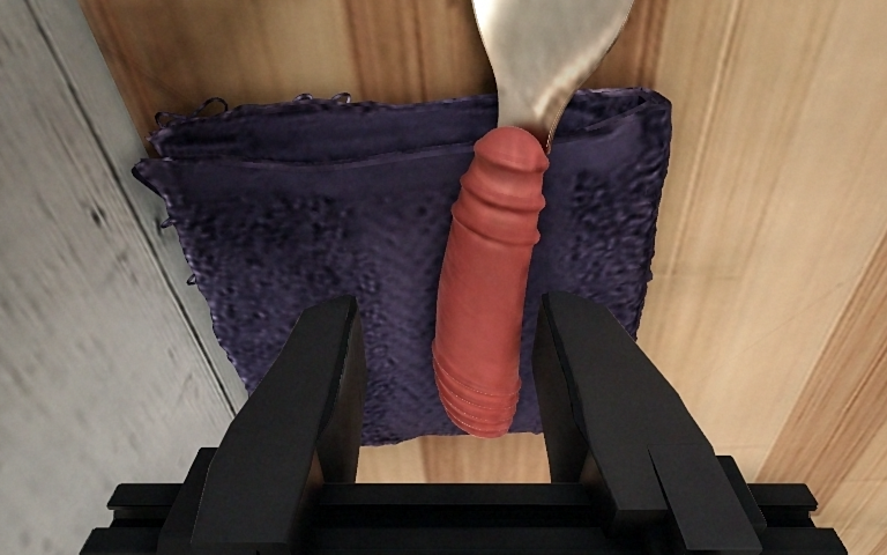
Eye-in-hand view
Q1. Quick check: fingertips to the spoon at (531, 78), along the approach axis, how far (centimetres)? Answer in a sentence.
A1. Along the tool axis, the spoon at (531, 78) sits beyond the tool tip by 1.5 centimetres.

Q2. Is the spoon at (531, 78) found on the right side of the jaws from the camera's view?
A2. Yes

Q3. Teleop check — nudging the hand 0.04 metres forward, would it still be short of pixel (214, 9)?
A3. No

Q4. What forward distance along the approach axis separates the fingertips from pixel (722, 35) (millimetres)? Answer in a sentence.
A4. Measured along the approach axis, the fingertips are short of pixel (722, 35) by 26 millimetres.

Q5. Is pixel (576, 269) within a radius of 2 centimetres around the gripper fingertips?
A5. No

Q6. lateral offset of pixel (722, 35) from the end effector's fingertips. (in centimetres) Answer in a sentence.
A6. The left-right offset of pixel (722, 35) with respect to the end effector is 5.1 centimetres to the right.

